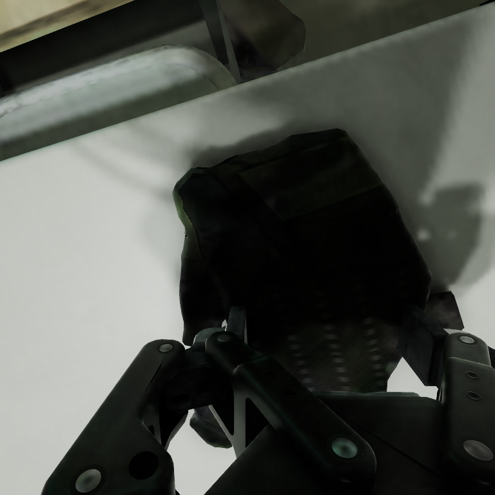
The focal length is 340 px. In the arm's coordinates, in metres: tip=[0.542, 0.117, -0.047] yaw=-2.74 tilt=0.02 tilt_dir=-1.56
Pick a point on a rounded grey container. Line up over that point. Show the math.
Rounded grey container: at (152, 55)
Where the gripper would land: (313, 302)
Offset right in the image ≈ -0.145 m
Offset up in the image ≈ 0.193 m
Image right, in the arm's axes = (cos(yaw), sin(yaw)) = (cos(-2.74), sin(-2.74)) = (-0.920, -0.391)
Image up, in the arm's axes = (-sin(yaw), cos(yaw)) = (0.391, -0.920)
Move = offset right × image right + offset up × image up = -0.145 × (-0.920, -0.391) + 0.193 × (0.391, -0.920) = (0.209, -0.121) m
Goal = tip + move = (0.542, 0.117) + (0.209, -0.121) = (0.751, -0.004) m
Length of the move = √(0.209² + (-0.121)²) = 0.241 m
Lined up before the move (within 0.02 m)? 0.241 ≥ 0.02, so no
